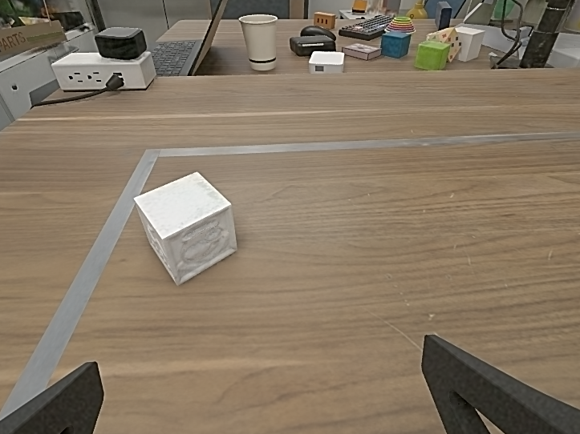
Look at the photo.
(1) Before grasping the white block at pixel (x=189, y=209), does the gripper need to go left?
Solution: Yes
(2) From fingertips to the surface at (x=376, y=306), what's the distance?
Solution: 14.7 centimeters
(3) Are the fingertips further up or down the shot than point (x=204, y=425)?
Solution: Up
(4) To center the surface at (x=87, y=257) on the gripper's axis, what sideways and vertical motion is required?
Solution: 14.2 centimeters to the left and 5.0 centimeters down
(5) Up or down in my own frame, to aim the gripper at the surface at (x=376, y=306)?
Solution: Down
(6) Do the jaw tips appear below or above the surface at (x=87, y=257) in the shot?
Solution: Below
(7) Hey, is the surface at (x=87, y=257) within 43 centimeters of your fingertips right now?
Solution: Yes
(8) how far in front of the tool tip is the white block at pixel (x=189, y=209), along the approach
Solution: 13.7 centimeters
